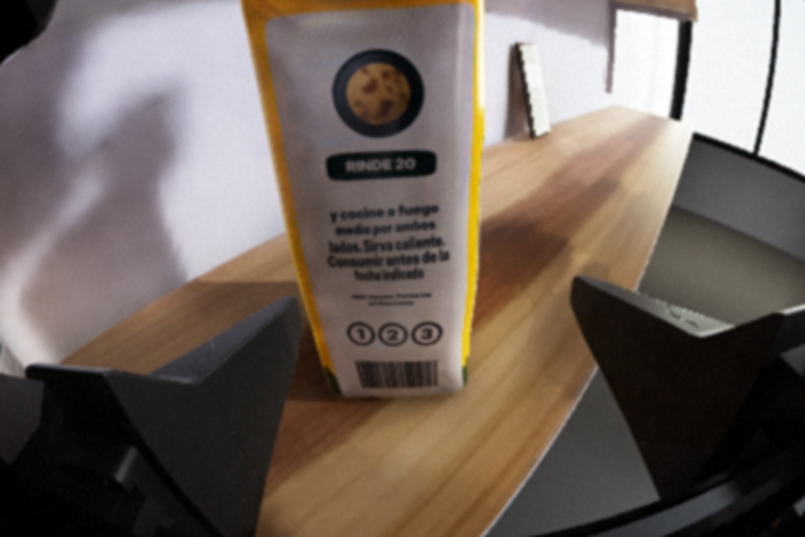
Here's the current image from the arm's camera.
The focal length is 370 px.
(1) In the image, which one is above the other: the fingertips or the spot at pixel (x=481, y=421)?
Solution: the fingertips
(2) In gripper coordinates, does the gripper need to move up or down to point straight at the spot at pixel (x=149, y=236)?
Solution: down
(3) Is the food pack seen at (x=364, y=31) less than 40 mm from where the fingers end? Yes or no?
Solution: no
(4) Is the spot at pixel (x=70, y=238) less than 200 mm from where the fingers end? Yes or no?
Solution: no
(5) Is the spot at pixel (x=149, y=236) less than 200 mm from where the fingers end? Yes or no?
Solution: no
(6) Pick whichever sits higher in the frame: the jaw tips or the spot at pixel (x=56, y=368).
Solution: the jaw tips
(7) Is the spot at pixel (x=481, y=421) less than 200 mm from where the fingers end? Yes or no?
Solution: yes
